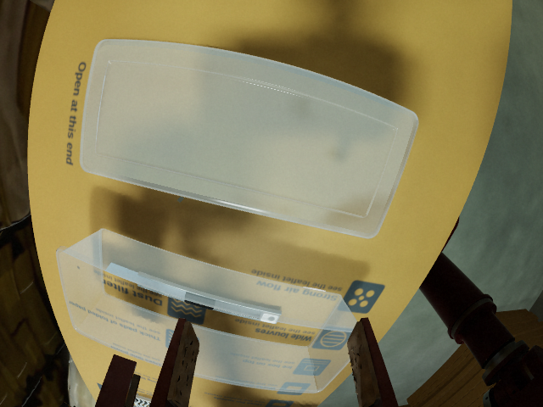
[request] distance camera the clear plastic cover located at column 280, row 162
Use cm.
[reply] Close to 19.7cm.
[request] how far away is the clear plastic tray located at column 239, row 359 from the camera in this shot
Use cm.
[reply] The camera is 24.4cm from the clear plastic tray located at column 239, row 359.
[request] Report the point-to-point distance between the clear plastic cover located at column 280, row 162 and the clear plastic tray located at column 239, row 359. Use cm.
[reply] That's roughly 21.5cm.
[request] How far back from the lens is the spot at pixel column 376, row 317, in cm?
[reply] The spot at pixel column 376, row 317 sits about 27.0cm away.
[request] depth of the spot at pixel column 30, row 246
Use cm.
[reply] About 97.2cm from the camera.
